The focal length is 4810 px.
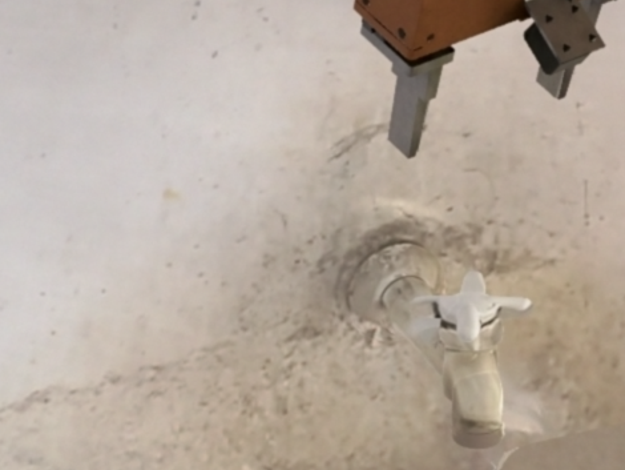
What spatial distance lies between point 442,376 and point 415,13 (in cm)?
23.3

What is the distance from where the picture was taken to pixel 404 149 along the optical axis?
7.404 ft

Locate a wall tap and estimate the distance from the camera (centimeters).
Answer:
(394, 270), 239.2 centimeters

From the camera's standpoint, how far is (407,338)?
2.373 meters

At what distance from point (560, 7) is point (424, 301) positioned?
17.7 cm

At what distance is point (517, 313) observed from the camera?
7.572ft

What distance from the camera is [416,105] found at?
7.330ft

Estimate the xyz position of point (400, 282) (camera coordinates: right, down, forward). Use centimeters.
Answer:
(4.4, 2.4, 238.5)

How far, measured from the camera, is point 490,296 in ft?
7.586

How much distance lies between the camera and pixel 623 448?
1623mm

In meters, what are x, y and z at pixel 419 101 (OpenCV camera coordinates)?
(0.050, -0.062, 2.234)

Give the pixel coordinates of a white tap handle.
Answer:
(483, 313)

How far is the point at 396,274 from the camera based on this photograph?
2.391 meters

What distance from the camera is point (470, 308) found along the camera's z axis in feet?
7.548
